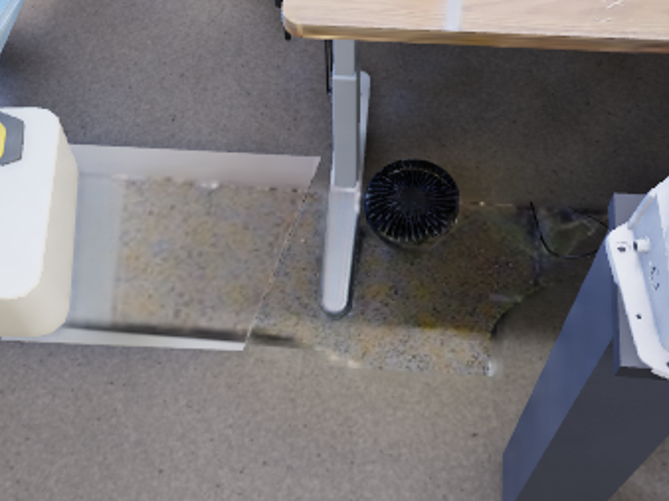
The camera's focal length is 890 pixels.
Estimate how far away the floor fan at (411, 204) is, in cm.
191.9
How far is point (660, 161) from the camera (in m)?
2.01
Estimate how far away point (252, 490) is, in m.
1.76
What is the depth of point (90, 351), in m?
1.93
